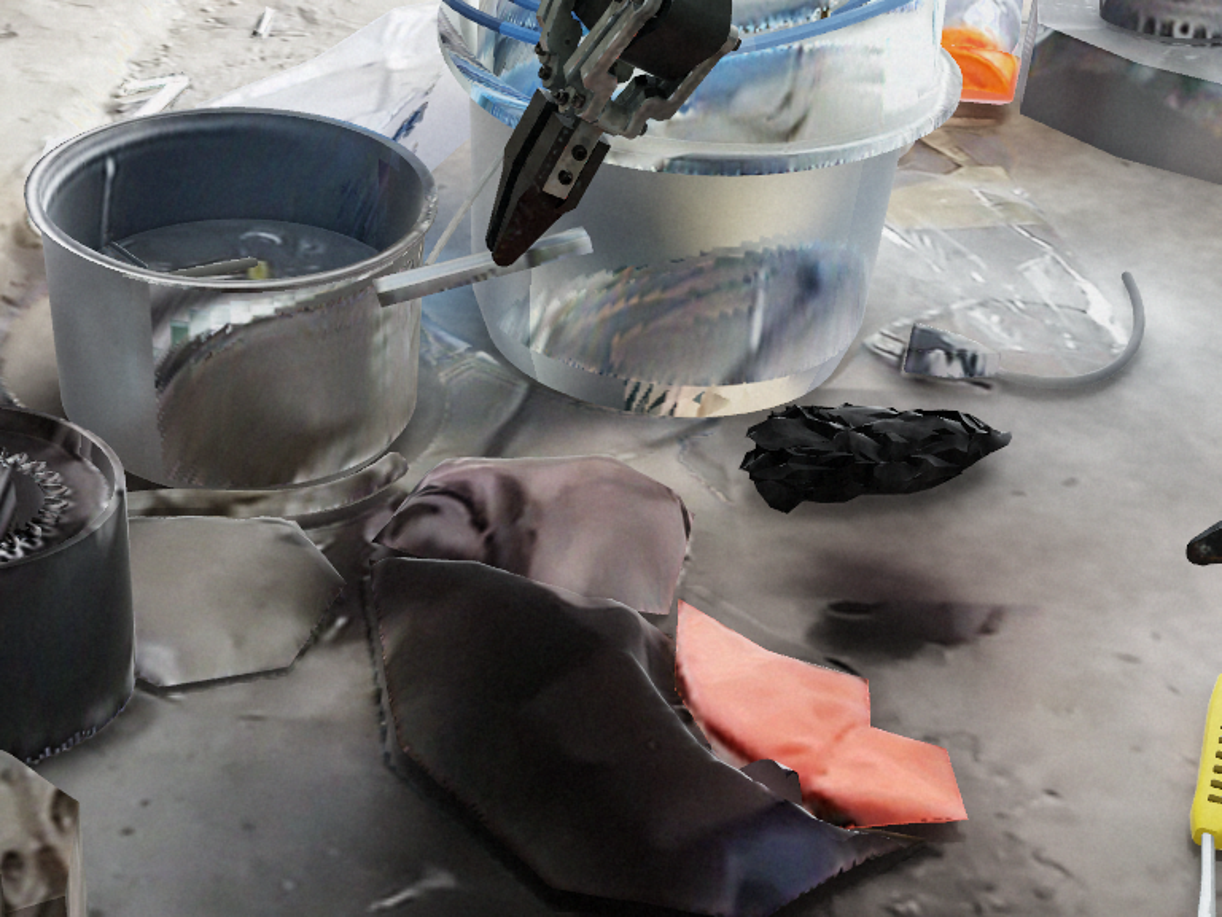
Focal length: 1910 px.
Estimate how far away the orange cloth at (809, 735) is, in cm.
69.2
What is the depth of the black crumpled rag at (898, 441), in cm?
88.0
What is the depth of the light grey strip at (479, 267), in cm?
68.6
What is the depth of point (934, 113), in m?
0.847
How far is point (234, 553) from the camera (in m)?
0.742
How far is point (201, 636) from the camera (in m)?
0.703
